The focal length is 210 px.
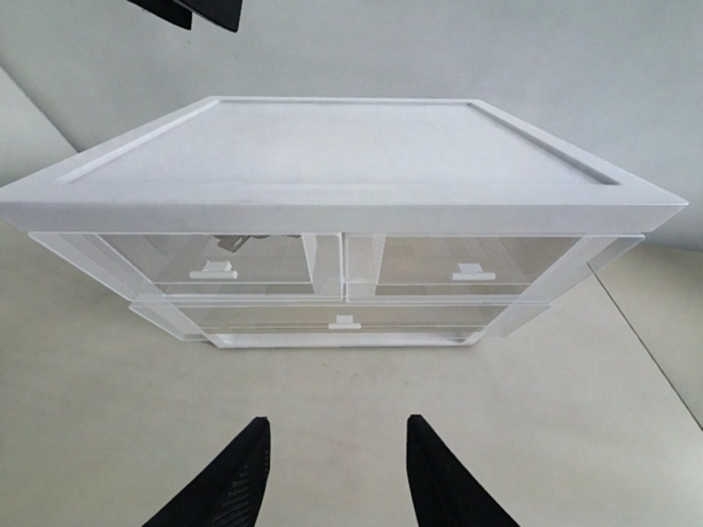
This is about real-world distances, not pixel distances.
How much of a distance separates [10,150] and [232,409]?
3.168 ft

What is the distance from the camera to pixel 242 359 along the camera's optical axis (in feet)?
0.90

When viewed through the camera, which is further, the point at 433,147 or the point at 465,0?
the point at 465,0

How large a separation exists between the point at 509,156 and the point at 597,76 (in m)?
0.34

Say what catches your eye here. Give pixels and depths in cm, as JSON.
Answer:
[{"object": "white drawer cabinet", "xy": [438, 203], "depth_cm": 10.2}]

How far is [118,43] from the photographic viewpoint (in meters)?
0.42

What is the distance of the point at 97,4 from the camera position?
14.96 inches

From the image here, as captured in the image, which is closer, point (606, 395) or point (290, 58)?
point (606, 395)

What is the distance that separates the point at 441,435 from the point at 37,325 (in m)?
0.57

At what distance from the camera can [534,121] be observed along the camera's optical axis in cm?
34.6

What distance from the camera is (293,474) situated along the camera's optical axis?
203mm

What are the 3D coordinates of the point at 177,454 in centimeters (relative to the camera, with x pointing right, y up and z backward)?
(-17.8, -19.5, -21.2)

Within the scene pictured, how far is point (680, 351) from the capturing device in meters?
0.29

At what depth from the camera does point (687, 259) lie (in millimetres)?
410

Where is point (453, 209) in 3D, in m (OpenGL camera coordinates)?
(0.051, 0.027, -0.104)

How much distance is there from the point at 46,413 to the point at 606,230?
1.746ft

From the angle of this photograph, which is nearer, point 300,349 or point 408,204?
point 408,204

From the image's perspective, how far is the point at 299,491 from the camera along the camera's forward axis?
0.20m
